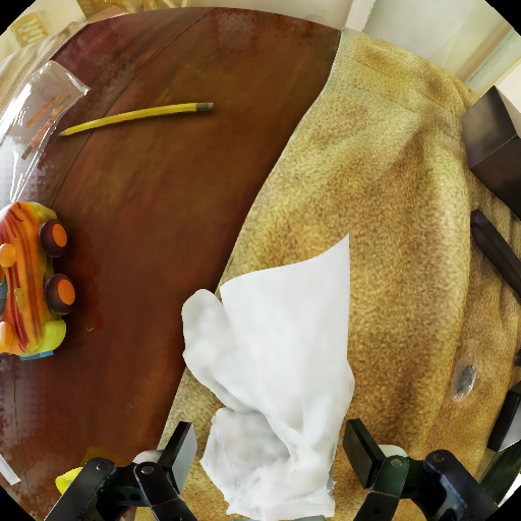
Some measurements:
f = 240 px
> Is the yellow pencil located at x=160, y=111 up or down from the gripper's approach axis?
up
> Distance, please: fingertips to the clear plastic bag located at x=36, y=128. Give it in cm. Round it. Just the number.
32
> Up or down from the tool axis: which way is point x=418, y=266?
up
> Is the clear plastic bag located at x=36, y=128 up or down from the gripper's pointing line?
up
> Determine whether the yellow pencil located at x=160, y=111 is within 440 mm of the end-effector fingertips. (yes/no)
Yes.
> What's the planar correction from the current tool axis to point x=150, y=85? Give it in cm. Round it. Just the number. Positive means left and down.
(11, -26)
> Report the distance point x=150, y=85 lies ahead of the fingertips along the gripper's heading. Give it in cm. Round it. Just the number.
4
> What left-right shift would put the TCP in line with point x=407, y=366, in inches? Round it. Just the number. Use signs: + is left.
-4
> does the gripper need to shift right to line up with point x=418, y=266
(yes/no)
Yes.
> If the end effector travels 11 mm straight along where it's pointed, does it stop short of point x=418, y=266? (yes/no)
Yes.
